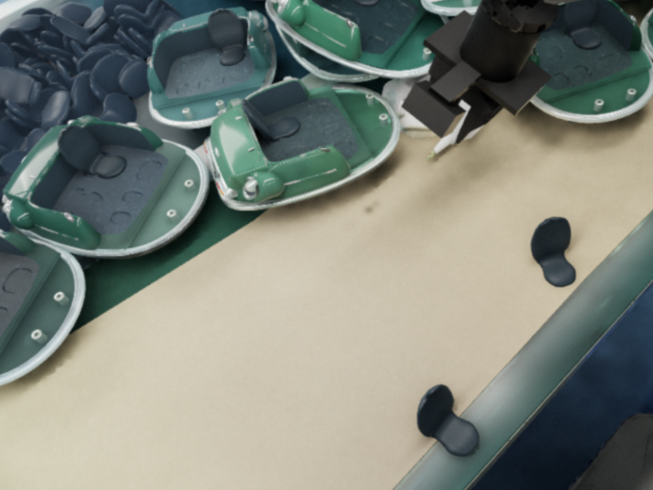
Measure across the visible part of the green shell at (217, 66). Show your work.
Real size ≈ 14.6 cm
Edge pixels: (149, 86), (275, 50)
Apparent size = √((275 − 149)² + (86 − 50)²) = 131 px
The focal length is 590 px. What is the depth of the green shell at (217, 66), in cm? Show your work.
Distance = focal length × real size / apparent size = 590 × 14.6 / 131 = 65.8 cm
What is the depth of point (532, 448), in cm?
115.8
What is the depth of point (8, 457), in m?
0.479
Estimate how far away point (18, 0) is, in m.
0.825
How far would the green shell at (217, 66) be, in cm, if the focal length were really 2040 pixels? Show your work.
Distance = focal length × real size / apparent size = 2040 × 14.6 / 131 = 227.4 cm
